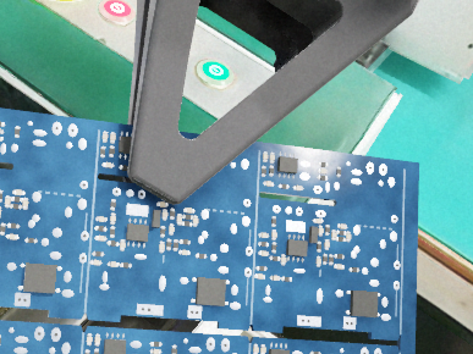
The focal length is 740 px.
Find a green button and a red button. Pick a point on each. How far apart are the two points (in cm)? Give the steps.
Green button: at (213, 72), depth ≈ 41.0 cm
Red button: at (122, 11), depth ≈ 42.6 cm
Gap in the image plane ≈ 6.4 cm
Depth gap = 42.6 − 41.0 = 1.6 cm
Total distance = √(gap in the image plane² + depth gap²) = √(6.4² + 1.6²) = 6.6 cm
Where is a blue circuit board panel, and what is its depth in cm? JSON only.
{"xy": [64, 241], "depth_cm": 17.7}
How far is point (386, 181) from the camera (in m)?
0.20
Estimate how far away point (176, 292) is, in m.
0.18
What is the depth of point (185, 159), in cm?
17.9
